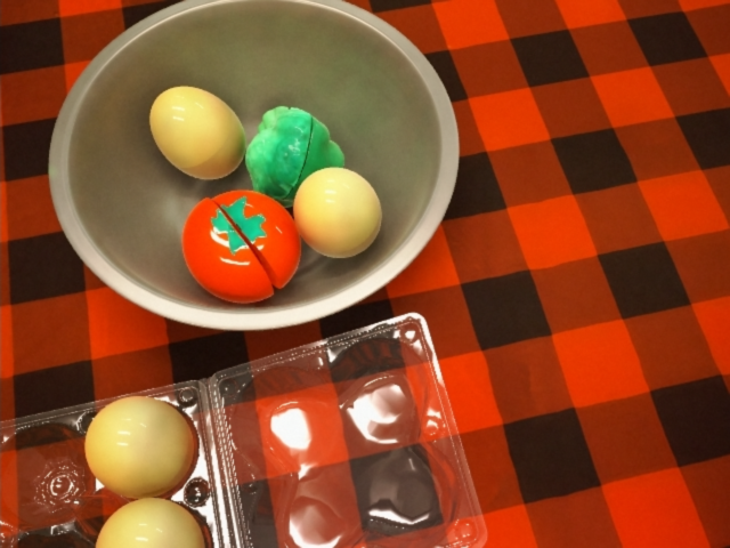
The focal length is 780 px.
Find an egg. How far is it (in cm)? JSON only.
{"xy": [147, 457], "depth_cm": 32.5}
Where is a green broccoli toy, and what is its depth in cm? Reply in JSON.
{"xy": [285, 138], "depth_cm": 40.8}
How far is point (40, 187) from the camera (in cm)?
45.1
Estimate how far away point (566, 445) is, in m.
0.39
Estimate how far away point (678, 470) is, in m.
0.39
